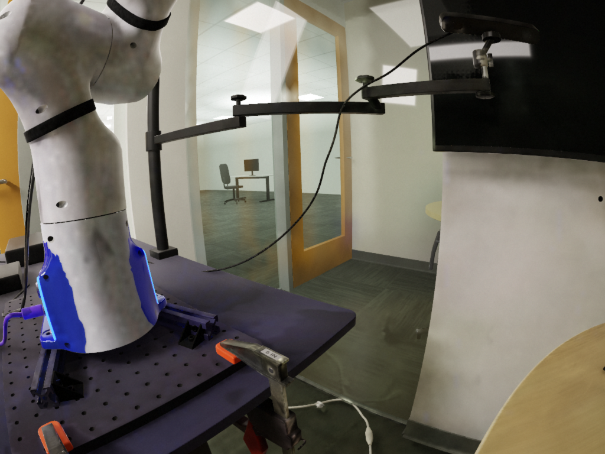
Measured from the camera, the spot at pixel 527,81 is 442mm away.
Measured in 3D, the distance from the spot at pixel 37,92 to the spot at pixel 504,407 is 549mm.
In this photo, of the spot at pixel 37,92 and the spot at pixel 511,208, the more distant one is the spot at pixel 511,208.
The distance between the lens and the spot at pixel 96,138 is 239mm.
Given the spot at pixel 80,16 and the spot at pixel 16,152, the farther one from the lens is the spot at pixel 16,152.
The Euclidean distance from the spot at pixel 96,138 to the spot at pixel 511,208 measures 797mm.
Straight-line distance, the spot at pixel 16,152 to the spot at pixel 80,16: 1161mm.
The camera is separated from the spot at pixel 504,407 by 214mm.
